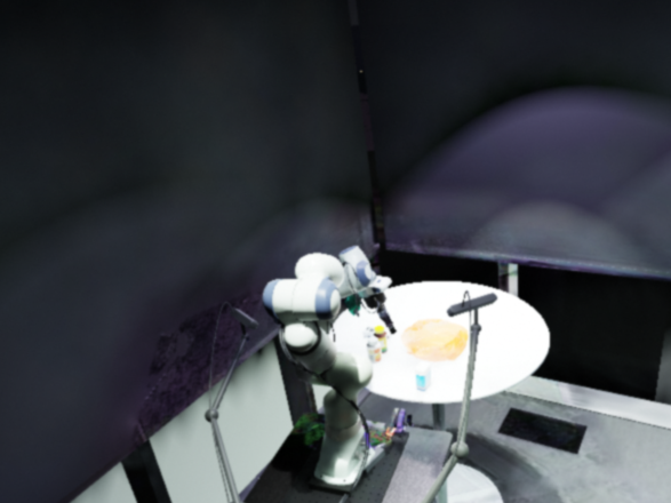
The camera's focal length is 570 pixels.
[request] 1.4 m — is the spot at pixel (341, 340) closer than that to the camera? Yes or no?
[reply] no
[request] Hey, which is nearer the camera, the spot at pixel (409, 309) or the spot at pixel (608, 450)? Reply in plain English.
[reply] The spot at pixel (409, 309) is nearer the lens.
[request] Need depth of the spot at pixel (364, 444) from the camera. Reply in plain English.
[reply] Somewhere near 1.82 m.
[request] Seen from the camera, which is farther off, the spot at pixel (633, 481) or the spot at pixel (149, 446)? Reply in plain English.
[reply] The spot at pixel (633, 481) lies farther out.
[request] What's the distance to the spot at pixel (313, 308) from the camera position? Reply in plain English.
[reply] It's 1.49 m away.
[request] Find the distance between the spot at pixel (149, 446) and the spot at pixel (341, 340). Reply in plain English.
[reply] Around 0.89 m, point to point.
[request] Any idea how far the spot at pixel (409, 309) is from the spot at pixel (608, 450)? Reply in plain English.
[reply] It comes to 1.42 m.
